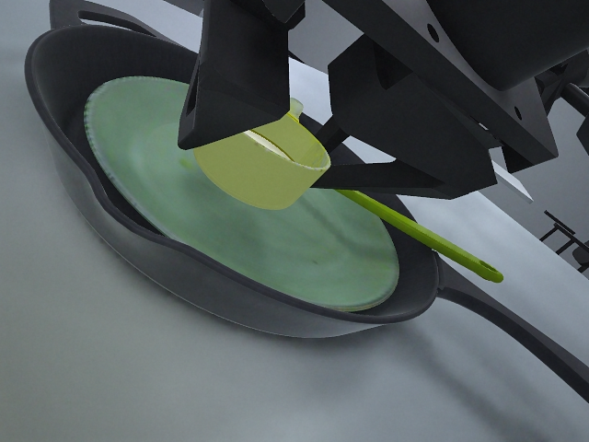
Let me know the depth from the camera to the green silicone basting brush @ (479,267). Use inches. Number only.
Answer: 7.7
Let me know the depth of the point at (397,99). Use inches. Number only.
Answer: 3.0
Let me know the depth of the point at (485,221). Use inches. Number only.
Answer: 23.6
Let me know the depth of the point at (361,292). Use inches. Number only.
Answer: 6.5
